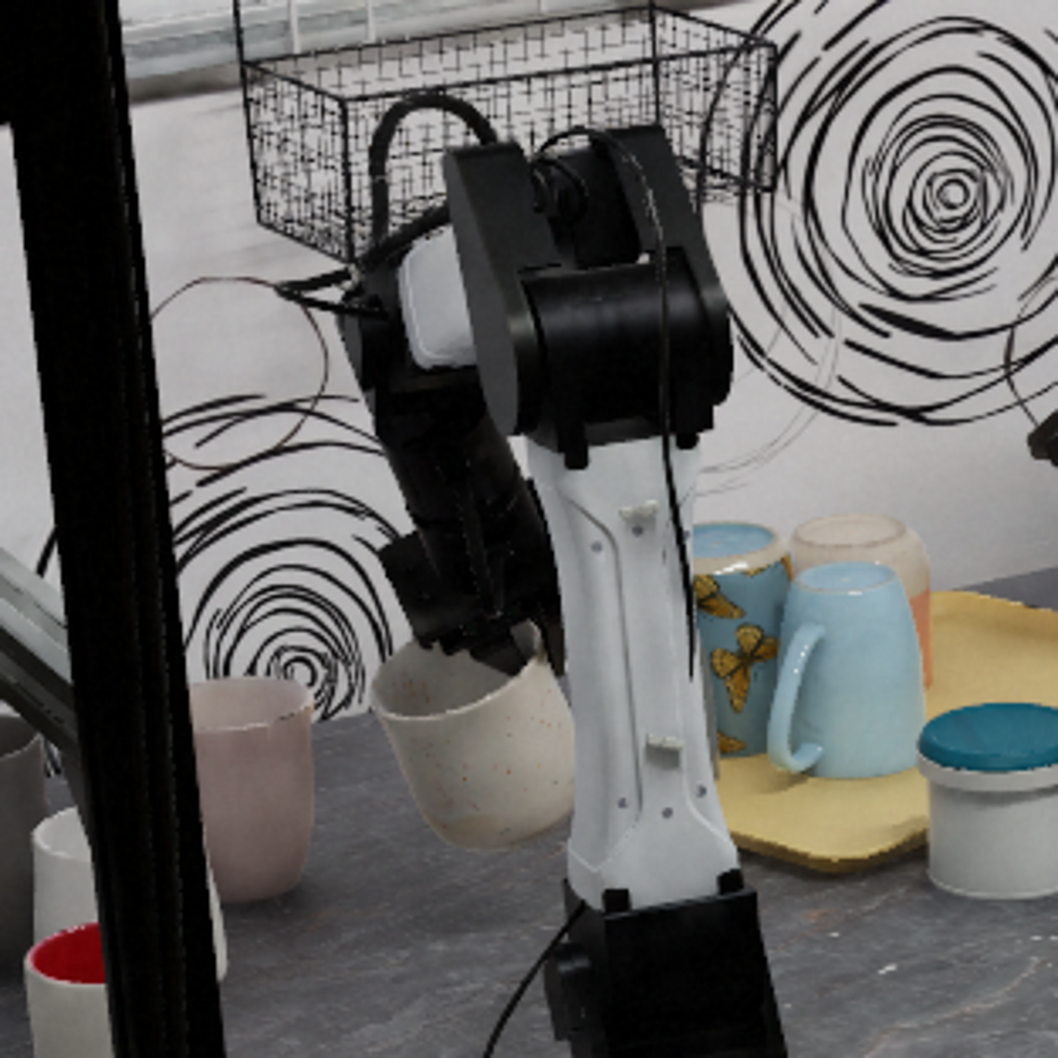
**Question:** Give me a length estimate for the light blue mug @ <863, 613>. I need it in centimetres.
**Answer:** About 12 centimetres.

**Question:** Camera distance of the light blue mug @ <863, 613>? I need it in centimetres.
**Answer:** About 233 centimetres.

